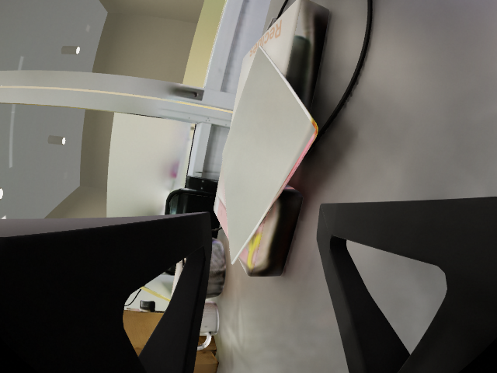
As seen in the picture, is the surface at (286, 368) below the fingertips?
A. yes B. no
A.
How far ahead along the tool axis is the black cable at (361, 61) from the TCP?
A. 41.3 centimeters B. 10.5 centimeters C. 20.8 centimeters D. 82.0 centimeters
B.
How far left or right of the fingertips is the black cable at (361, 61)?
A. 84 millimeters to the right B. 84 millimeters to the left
A.
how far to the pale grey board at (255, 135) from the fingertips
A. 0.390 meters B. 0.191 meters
B.
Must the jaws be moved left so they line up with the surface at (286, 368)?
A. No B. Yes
A.
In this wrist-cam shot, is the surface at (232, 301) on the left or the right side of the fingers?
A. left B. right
A.
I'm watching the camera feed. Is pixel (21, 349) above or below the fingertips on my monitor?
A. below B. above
A.
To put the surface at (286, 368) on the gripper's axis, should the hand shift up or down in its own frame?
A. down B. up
A.
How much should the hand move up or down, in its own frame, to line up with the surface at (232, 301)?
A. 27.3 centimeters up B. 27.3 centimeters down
B.
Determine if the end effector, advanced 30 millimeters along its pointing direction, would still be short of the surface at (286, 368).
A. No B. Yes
B.
